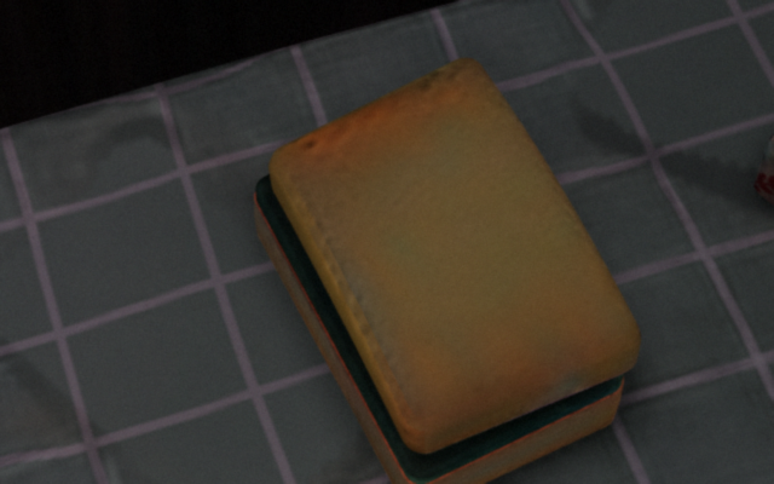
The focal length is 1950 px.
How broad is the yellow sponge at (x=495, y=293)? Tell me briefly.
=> Probably around 6.9 cm.
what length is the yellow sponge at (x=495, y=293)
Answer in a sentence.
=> That's around 9.9 cm.
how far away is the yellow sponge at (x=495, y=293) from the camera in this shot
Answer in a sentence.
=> Its depth is about 51.1 cm.
